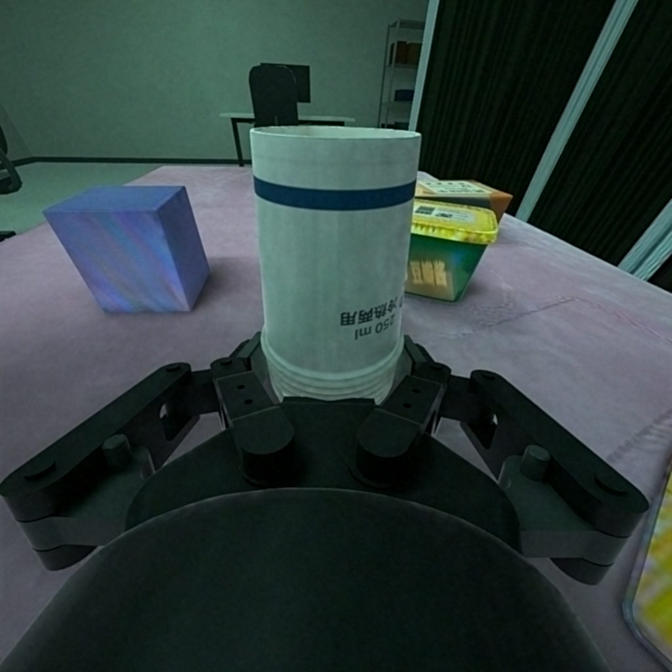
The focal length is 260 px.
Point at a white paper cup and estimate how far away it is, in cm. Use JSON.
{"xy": [357, 262], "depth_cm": 8.3}
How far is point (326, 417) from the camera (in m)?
0.079
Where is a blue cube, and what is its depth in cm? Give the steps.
Location: (136, 254)
Opposite edges: (125, 185), (126, 312)
Size in pixels = sqrt((126 - 125)^2 + (312 - 185)^2) = 127 px
Actual size: about 9.7 cm
Depth = focal length * actual size / size in pixels = 260 * 9.7 / 127 = 19.9 cm
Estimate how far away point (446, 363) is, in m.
0.180
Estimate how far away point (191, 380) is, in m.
0.104
